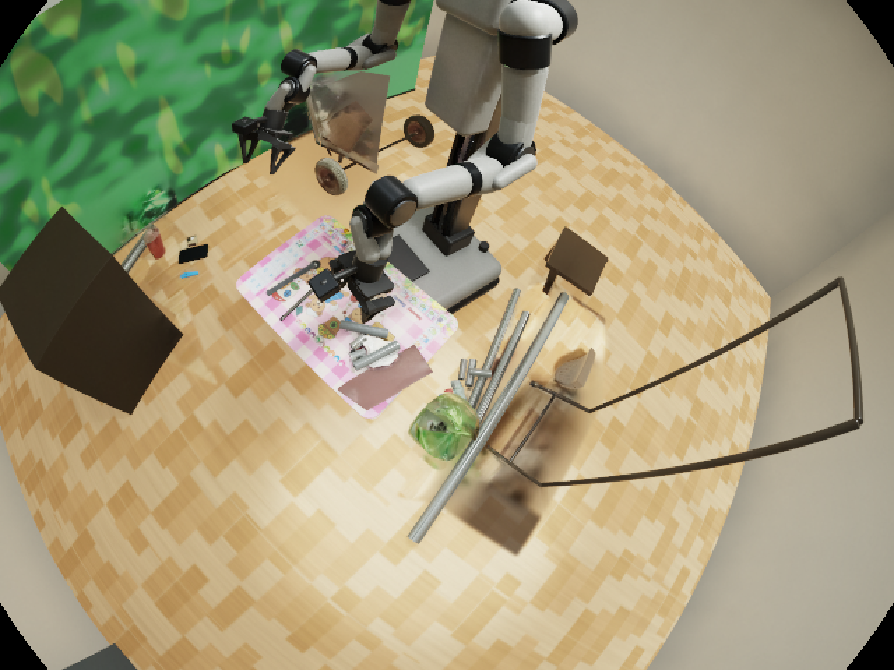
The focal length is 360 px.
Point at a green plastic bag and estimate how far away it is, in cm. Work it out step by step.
Pixel: (447, 401)
Opposite edges: (424, 449), (469, 405)
Size in the image = √((469 - 424)² + (449 - 405)²) = 63 px
True size ≈ 21.2 cm
Depth = focal length × true size / size in the image = 360 × 21.2 / 63 = 121.1 cm
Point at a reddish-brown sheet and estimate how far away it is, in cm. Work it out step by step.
Pixel: (411, 367)
Opposite edges: (350, 400), (423, 357)
Size in the image = √((423 - 350)² + (400 - 357)²) = 85 px
True size ≈ 24.0 cm
Depth = focal length × true size / size in the image = 360 × 24.0 / 85 = 101.6 cm
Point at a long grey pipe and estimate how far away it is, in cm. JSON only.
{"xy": [489, 398], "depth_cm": 130.3}
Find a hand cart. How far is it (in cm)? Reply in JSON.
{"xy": [331, 95], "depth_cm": 151.4}
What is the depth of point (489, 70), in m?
0.596
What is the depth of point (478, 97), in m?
0.658
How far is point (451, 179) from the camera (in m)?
0.540
